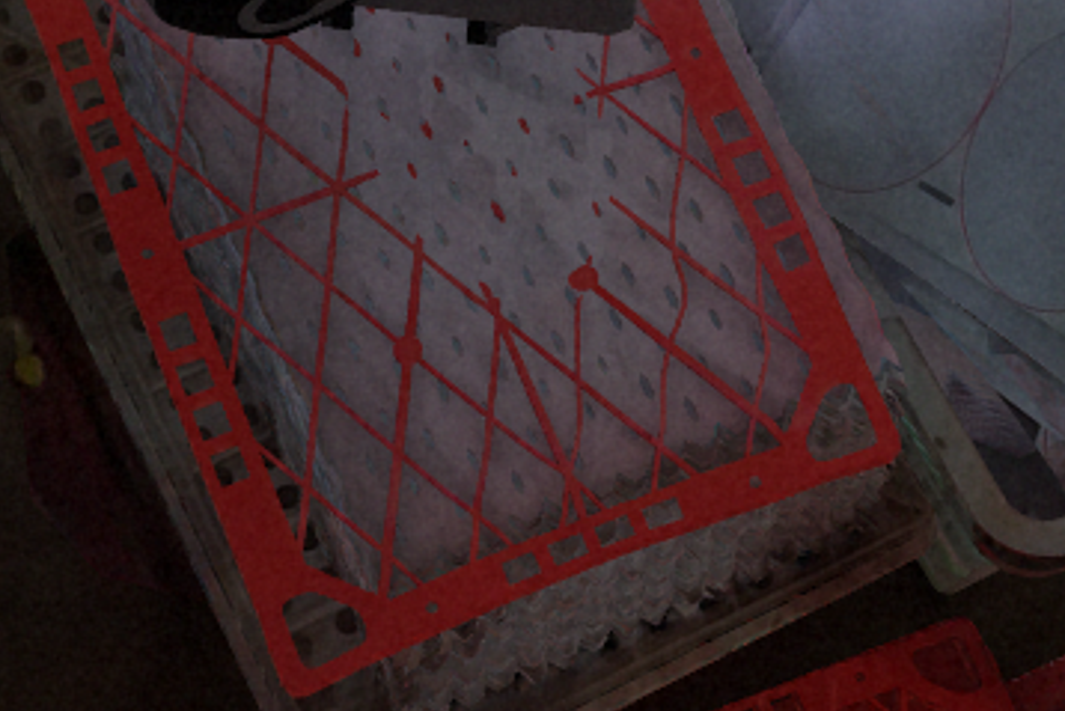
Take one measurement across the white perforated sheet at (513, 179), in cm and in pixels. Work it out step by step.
Physical size ~ 12.1 cm
Endpoints: (443, 268), (600, 71)
Size in pixels = sqrt((600 - 443)**2 + (268 - 71)**2) = 252 px
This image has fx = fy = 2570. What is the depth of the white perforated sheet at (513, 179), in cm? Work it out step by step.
Depth = focal length * physical size / size in pixels = 2570 * 12.1 / 252 = 123.4 cm
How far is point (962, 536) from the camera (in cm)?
141.0
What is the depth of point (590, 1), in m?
1.117
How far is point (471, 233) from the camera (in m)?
1.169
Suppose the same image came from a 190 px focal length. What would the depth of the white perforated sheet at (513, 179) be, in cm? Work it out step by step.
Depth = focal length * physical size / size in pixels = 190 * 12.1 / 252 = 9.1 cm
